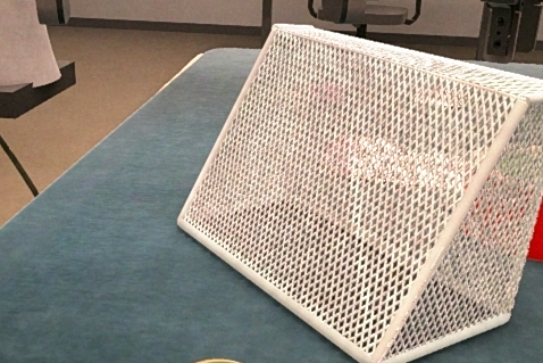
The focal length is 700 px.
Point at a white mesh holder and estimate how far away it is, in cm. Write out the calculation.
Position in the image: (460, 73)
Endpoints: (324, 336), (405, 49)
Span in the image = √((405 - 324)² + (336 - 49)²) = 298 px
Actual span ≈ 15.6 cm
Depth = focal length × actual span / span in the image = 700 × 15.6 / 298 = 36.6 cm
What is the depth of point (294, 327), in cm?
35.6
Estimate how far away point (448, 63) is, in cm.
36.2
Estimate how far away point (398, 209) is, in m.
0.332
